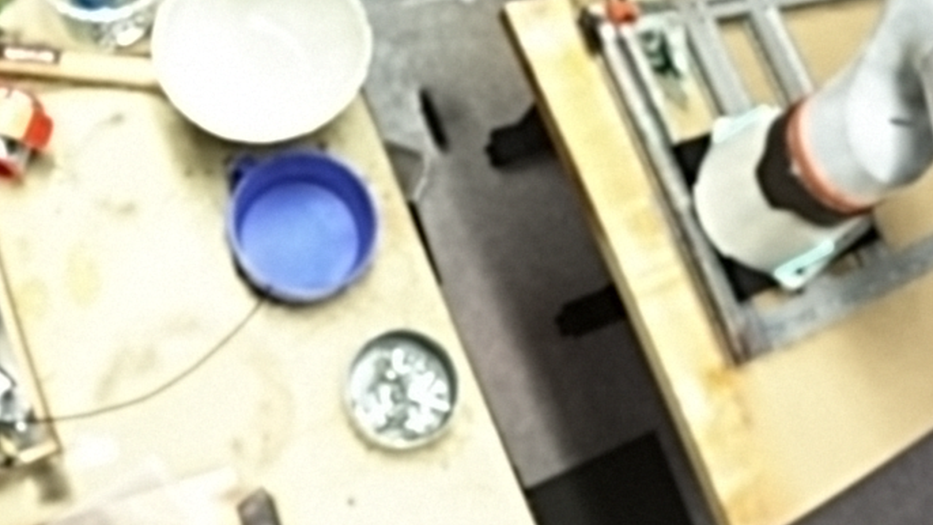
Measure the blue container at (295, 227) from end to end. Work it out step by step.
Physical size ≈ 10.6 cm
Endpoints: (228, 225), (379, 225)
Size in the image = 379 − 228 = 151 px
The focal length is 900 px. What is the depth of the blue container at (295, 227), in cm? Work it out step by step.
Distance from the camera = focal length × physical size ÷ size in the image = 900 × 10.6 ÷ 151 = 63.2 cm
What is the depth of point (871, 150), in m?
0.661
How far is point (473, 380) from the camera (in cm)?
66.8
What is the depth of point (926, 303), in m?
0.987
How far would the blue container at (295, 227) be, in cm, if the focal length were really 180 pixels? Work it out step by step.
Distance from the camera = focal length × physical size ÷ size in the image = 180 × 10.6 ÷ 151 = 12.6 cm
